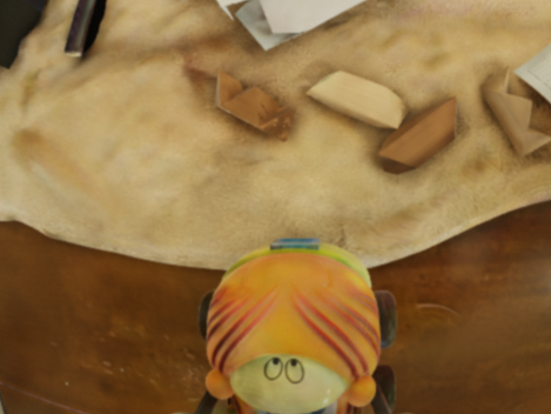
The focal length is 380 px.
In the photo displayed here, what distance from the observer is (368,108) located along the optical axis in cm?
21.3

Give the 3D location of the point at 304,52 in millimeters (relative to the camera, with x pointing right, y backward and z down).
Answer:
(19, -242, -106)

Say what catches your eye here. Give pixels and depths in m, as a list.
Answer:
- orange toy car [314,334]: 0.140 m
- black rod [86,29]: 0.273 m

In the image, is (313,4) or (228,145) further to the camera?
(228,145)

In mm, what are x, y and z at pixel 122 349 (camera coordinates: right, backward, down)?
(-135, -294, 123)

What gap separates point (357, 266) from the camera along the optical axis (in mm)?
169

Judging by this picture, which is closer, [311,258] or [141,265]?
[311,258]

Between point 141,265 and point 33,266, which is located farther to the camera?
point 33,266

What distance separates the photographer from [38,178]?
30.0cm

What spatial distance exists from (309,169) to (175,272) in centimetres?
12.8

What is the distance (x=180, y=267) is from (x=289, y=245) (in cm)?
13.4

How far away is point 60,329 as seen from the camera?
12.28 inches

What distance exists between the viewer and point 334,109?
0.792 ft

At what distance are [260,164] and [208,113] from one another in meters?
0.053

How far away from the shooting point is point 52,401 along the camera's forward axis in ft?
1.059

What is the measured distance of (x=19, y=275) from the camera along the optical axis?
1.064ft

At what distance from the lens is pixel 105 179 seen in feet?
0.918

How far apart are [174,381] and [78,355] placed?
0.109m
